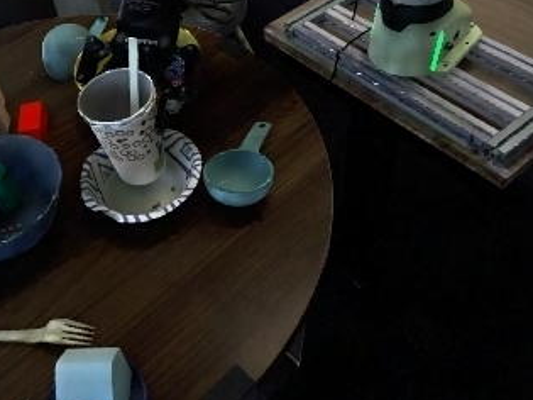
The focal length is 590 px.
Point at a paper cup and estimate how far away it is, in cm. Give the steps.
Pixel: (102, 95)
Edge pixels: (78, 110), (153, 85)
Span in the image = √((153 - 78)² + (110 - 85)²) = 79 px
Physical span ≈ 8.8 cm
Depth = focal length · physical span / span in the image = 590 · 8.8 / 79 = 65.7 cm
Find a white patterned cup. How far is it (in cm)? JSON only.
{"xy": [136, 144], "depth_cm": 64.9}
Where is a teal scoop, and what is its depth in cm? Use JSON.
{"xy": [237, 178], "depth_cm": 71.9}
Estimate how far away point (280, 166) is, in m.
0.727
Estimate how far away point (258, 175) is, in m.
0.712
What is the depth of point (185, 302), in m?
0.620
